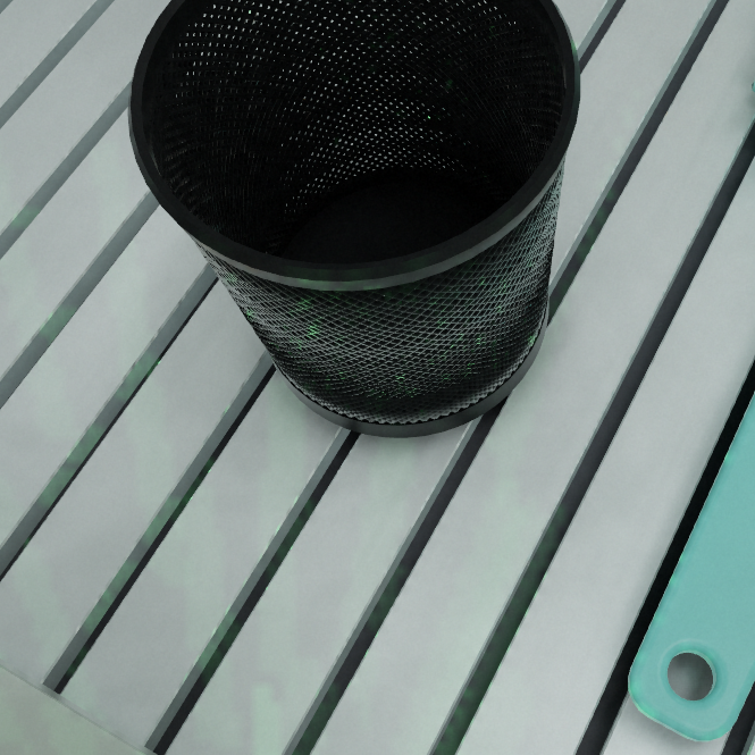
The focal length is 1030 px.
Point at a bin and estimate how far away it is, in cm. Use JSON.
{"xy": [359, 343], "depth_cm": 20.8}
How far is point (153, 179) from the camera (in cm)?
18.5
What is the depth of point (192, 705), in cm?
24.7
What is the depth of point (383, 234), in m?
0.287
